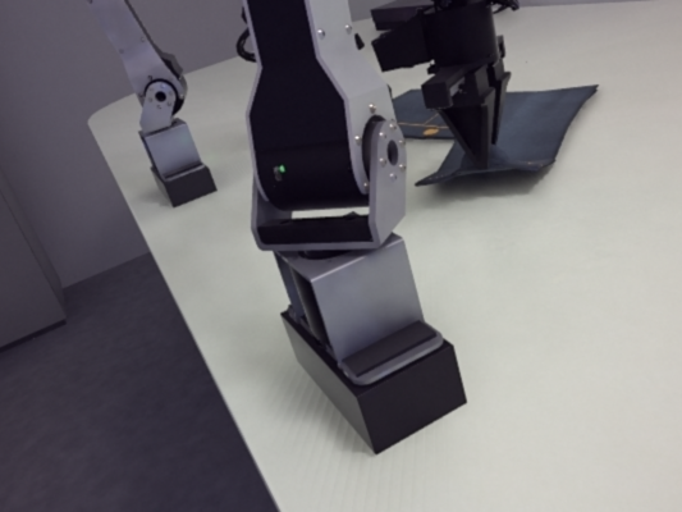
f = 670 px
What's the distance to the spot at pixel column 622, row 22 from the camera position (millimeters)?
Its depth is about 1127 mm.
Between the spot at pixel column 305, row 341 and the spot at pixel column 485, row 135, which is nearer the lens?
The spot at pixel column 305, row 341 is the nearer one.
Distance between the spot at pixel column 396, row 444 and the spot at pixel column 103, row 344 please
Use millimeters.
Around 2113 mm.
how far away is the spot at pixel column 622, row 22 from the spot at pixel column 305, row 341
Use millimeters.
They're about 985 mm apart.
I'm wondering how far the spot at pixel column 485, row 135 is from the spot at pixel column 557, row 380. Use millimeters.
Just about 272 mm.
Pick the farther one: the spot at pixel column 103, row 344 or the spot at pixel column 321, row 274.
The spot at pixel column 103, row 344 is deeper.
